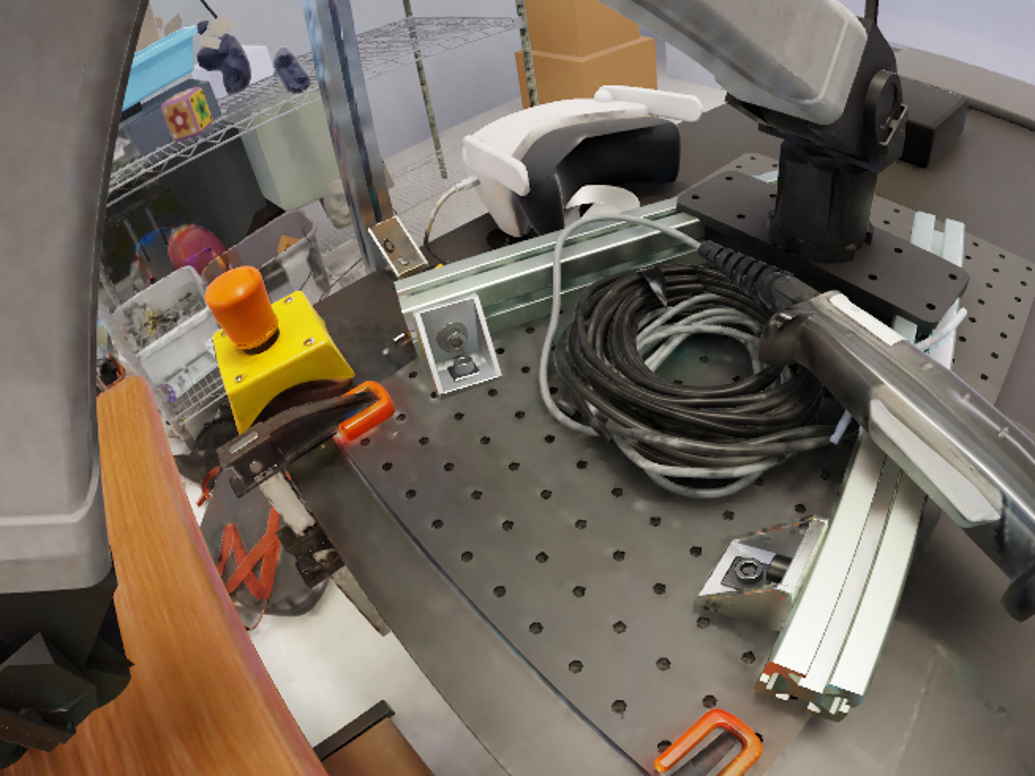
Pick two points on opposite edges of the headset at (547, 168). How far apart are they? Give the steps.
Actual span ≈ 18.1 cm
Endpoints: (475, 190), (678, 129)
Span in pixels = √((678 - 475)² + (190 - 129)²) = 212 px
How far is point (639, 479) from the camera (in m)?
0.29
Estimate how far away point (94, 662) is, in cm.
12.0
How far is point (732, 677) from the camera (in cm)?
20.7
